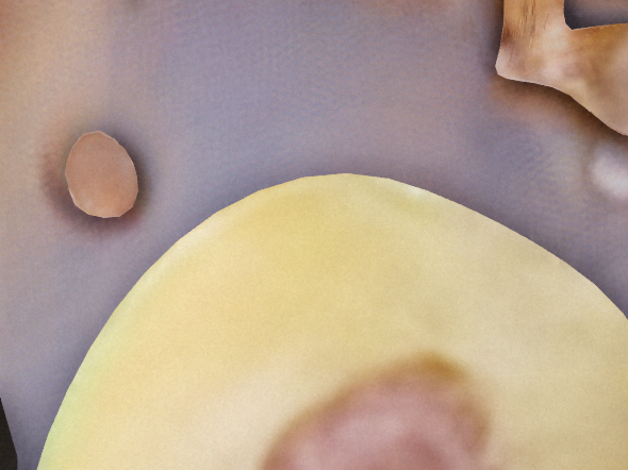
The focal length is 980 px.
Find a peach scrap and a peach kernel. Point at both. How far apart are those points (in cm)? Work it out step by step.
Peach scrap: at (609, 82), depth ≈ 13.0 cm
Peach kernel: at (102, 185), depth ≈ 12.9 cm
Offset across the image ≈ 6.8 cm
Depth offset = 13.0 − 12.9 = 0.1 cm
Straight-line distance = √(offset across the image² + depth offset²) = √(6.8² + 0.1²) = 6.8 cm
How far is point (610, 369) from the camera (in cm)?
10.6
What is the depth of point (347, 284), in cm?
9.8
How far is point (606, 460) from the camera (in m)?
0.106
